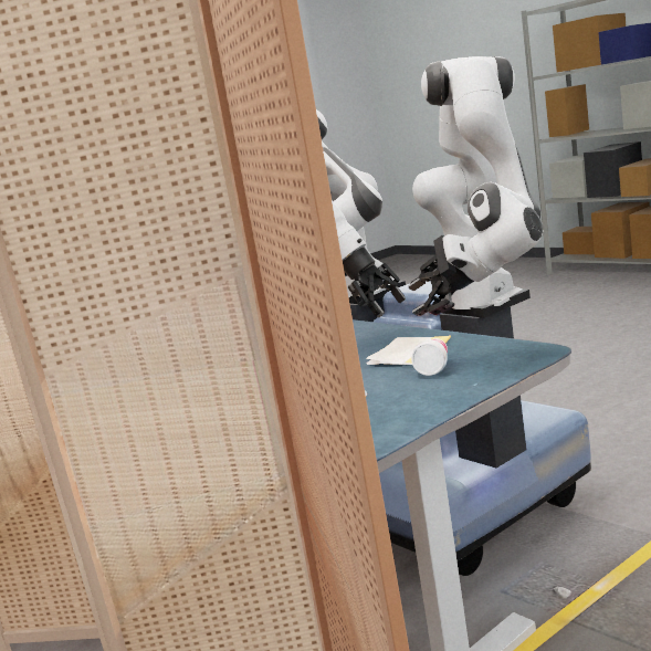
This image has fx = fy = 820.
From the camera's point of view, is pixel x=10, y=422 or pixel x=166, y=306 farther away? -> pixel x=10, y=422
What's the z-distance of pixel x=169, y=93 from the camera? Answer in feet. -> 4.3 feet
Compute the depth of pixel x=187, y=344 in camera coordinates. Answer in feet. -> 4.8 feet
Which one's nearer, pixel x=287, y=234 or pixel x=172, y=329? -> pixel x=287, y=234
